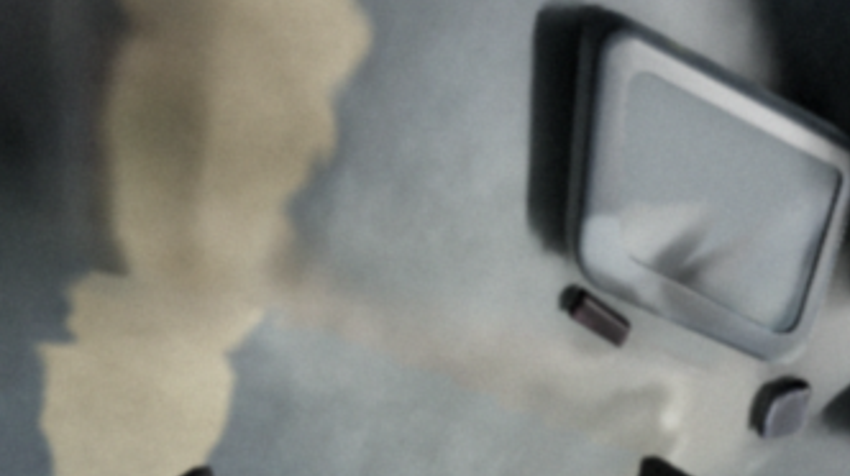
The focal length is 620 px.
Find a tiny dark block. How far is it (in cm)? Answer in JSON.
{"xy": [579, 305], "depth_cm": 19.3}
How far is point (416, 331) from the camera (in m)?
0.206
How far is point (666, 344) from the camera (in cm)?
21.4
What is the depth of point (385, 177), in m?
0.170
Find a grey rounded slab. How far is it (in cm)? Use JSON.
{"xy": [669, 165], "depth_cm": 15.2}
